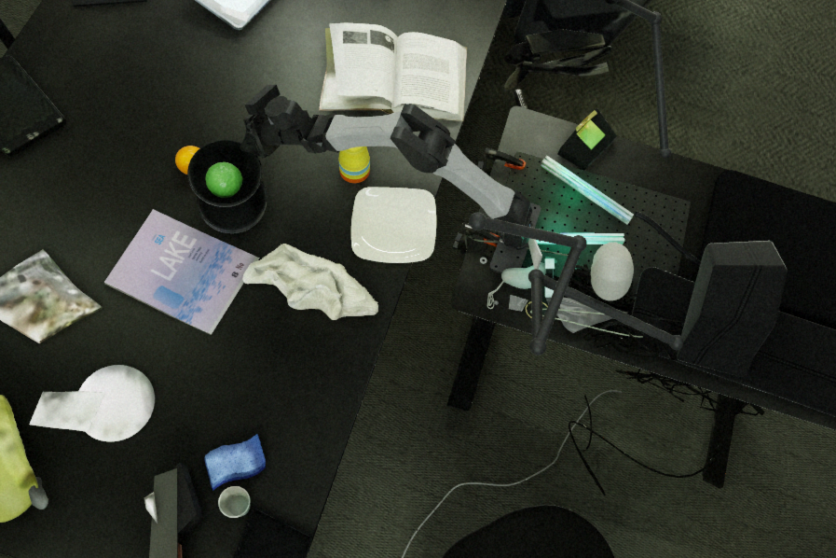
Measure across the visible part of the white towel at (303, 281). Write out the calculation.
Actual size ≈ 32.5 cm
Edges: (252, 262), (378, 309)
Size in the image = √((378 - 252)² + (309 - 262)²) = 134 px
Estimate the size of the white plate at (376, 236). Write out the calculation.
Actual size ≈ 21.0 cm
Edges: (351, 225), (435, 225)
Size in the image = 435 - 351 = 84 px
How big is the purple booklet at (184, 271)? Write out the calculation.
Actual size ≈ 29.0 cm
Edges: (129, 245), (234, 296)
Size in the image = √((234 - 129)² + (296 - 245)²) = 117 px
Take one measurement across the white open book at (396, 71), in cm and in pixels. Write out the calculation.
Actual size ≈ 38.1 cm
Edges: (327, 66), (465, 76)
Size in the image = √((465 - 327)² + (76 - 66)²) = 138 px
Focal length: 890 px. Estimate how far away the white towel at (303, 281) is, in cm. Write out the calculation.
Distance from the camera = focal length · actual size / size in the image = 890 · 32.5 / 134 = 215.9 cm
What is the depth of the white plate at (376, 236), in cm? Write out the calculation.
Distance from the camera = focal length · actual size / size in the image = 890 · 21.0 / 84 = 222.5 cm
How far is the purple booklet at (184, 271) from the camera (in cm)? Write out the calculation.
Distance from the camera = focal length · actual size / size in the image = 890 · 29.0 / 117 = 220.6 cm
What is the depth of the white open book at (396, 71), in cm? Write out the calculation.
Distance from the camera = focal length · actual size / size in the image = 890 · 38.1 / 138 = 245.7 cm
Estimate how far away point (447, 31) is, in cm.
257.3
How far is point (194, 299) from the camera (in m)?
2.110
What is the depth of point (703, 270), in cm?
202.5
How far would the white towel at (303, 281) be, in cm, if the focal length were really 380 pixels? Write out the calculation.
Distance from the camera = focal length · actual size / size in the image = 380 · 32.5 / 134 = 92.2 cm
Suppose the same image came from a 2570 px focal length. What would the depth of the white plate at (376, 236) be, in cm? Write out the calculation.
Distance from the camera = focal length · actual size / size in the image = 2570 · 21.0 / 84 = 642.5 cm
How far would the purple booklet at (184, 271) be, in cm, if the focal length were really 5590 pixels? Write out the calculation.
Distance from the camera = focal length · actual size / size in the image = 5590 · 29.0 / 117 = 1385.6 cm
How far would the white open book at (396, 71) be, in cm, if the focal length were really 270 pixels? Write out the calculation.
Distance from the camera = focal length · actual size / size in the image = 270 · 38.1 / 138 = 74.5 cm
